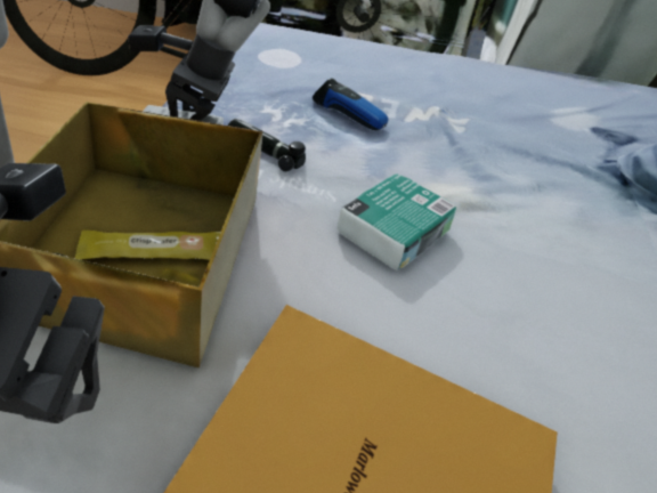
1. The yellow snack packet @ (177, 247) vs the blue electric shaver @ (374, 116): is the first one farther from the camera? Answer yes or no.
no
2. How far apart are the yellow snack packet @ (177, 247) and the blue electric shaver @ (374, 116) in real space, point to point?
17.6 inches
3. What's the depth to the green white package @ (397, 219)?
27.8 inches
